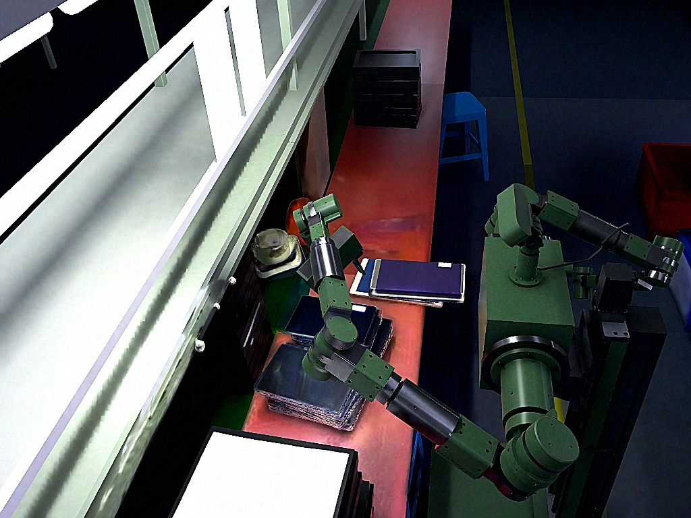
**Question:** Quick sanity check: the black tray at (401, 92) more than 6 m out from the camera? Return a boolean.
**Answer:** false

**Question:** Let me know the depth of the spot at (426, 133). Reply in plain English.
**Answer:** It's 2.9 m away.

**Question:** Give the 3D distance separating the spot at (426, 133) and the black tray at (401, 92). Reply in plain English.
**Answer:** 0.2 m or so.

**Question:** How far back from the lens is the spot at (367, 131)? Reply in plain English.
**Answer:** Roughly 2.9 m from the viewpoint.

